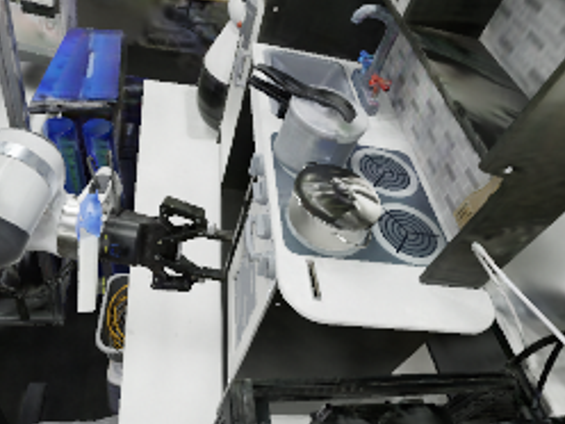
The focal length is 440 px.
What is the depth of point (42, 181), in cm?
52.0
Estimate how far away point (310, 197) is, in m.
0.564
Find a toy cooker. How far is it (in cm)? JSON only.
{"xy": [336, 112], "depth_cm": 64.1}
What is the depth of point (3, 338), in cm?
174.2
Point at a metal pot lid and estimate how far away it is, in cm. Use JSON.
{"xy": [317, 190], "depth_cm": 57.2}
